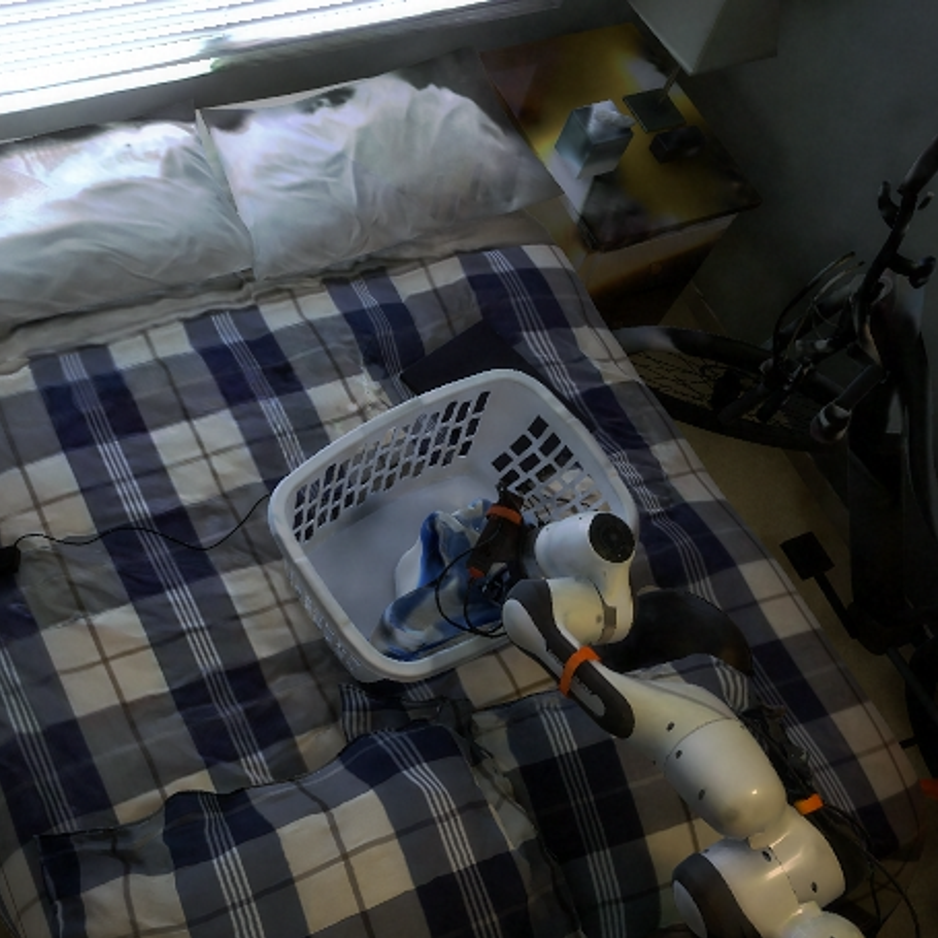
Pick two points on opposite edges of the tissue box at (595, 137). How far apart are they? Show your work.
Physical size ≈ 13.6 cm
Edge pixels: (563, 159), (614, 125)
Size in pixels = √((614 − 563)² + (159 − 125)²) = 61 px
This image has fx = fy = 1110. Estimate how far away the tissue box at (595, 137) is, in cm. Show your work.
Distance = focal length × physical size / size in pixels = 1110 × 13.6 / 61 = 247.5 cm
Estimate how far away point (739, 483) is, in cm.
302.5
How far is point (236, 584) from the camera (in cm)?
193.9
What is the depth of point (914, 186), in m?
2.061
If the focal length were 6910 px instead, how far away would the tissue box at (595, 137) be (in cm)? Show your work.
Distance = focal length × physical size / size in pixels = 6910 × 13.6 / 61 = 1540.6 cm
